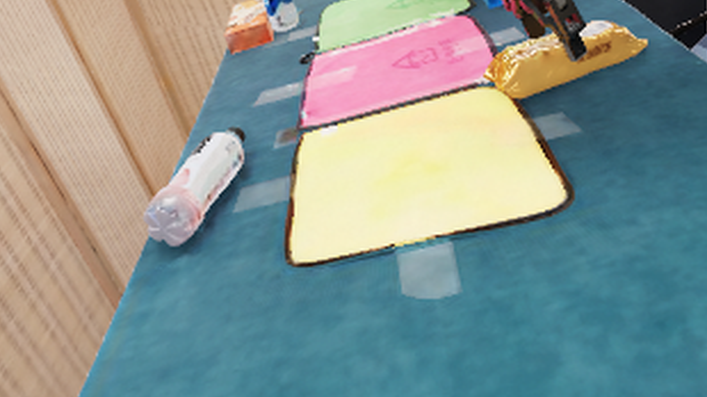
Checking: how far is the spot at (236, 247) from the plastic bottle at pixel (172, 227)?
7.9 cm.
depth of the pink cloth at pixel (423, 49)
101.8 cm.
What's the depth to the orange snack box at pixel (254, 21)?
128.8 cm.
Next: depth of the spot at (35, 274) minus depth of the spot at (443, 265).
57.6 cm.
Using depth, how far is the yellow cloth at pixel (386, 190) from the orange snack box at pixel (254, 21)?
72.4 cm.
